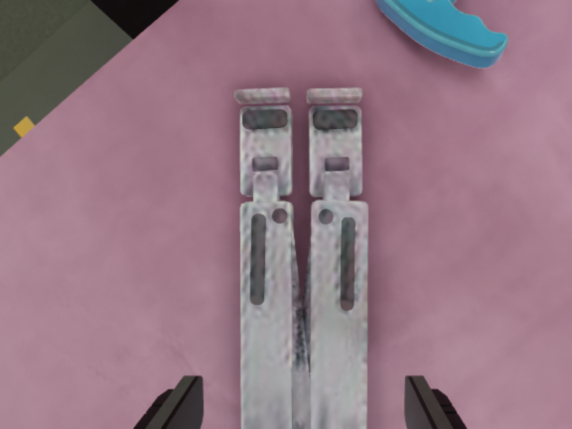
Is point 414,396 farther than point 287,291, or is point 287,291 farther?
point 287,291

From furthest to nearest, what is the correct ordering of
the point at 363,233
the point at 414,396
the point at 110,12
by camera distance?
the point at 110,12, the point at 363,233, the point at 414,396

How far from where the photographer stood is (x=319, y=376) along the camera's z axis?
0.580ft

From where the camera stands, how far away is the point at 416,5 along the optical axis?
167 millimetres

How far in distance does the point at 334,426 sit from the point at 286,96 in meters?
0.170

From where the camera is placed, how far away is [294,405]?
180mm

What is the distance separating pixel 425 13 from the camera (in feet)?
0.542

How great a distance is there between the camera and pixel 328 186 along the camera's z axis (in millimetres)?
176

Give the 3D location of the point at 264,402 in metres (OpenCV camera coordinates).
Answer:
(-0.011, 0.096, 0.180)

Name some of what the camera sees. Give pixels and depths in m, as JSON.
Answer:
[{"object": "folded laptop stand", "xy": [283, 365], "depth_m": 0.178}]

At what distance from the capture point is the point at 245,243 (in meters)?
0.179

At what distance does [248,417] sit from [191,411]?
5.5 centimetres

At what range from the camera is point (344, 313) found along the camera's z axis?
0.175 meters

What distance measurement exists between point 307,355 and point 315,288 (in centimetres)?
3.6

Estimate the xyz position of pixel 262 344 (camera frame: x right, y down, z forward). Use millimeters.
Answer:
(-12, 66, 179)

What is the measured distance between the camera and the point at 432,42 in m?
0.167

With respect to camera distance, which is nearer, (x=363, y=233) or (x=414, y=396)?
(x=414, y=396)

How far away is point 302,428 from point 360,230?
0.107 meters
